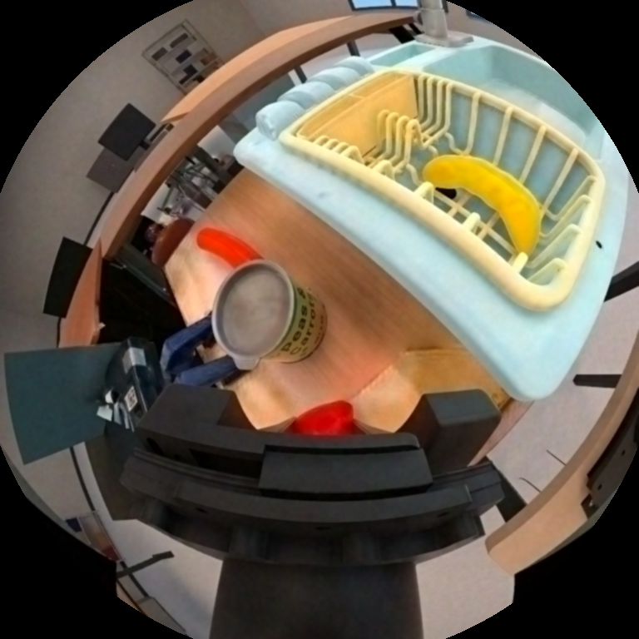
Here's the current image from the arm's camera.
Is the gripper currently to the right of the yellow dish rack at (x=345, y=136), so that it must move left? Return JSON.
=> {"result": false}
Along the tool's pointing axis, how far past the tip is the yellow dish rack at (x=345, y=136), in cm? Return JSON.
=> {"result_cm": 6.0}
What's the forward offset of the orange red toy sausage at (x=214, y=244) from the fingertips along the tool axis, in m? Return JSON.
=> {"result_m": 0.115}
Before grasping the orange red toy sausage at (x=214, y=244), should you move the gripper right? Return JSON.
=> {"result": false}
